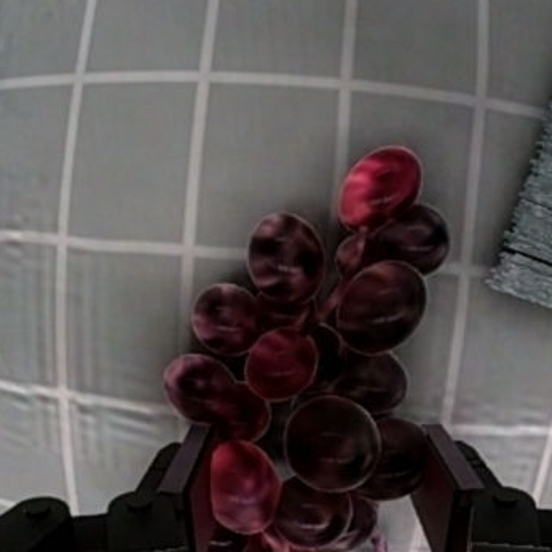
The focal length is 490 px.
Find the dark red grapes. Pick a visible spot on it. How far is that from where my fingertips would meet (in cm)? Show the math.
Where the fingertips would meet: at (317, 466), depth ≈ 12.2 cm
Dark red grapes: at (388, 224), depth ≈ 11.4 cm
Forward = object depth - fingertip depth = 11.4 - 12.2 = -0.8 cm
Right of the fingertips ≈ 1.6 cm
Down from the fingertips ≈ -6.1 cm
Distance = √(forward² + right² + down²) = √((-0.8)² + 1.6² + (-6.1)²) = 6.4 cm
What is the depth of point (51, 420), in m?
0.141
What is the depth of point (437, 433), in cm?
11.5
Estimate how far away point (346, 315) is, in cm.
10.5
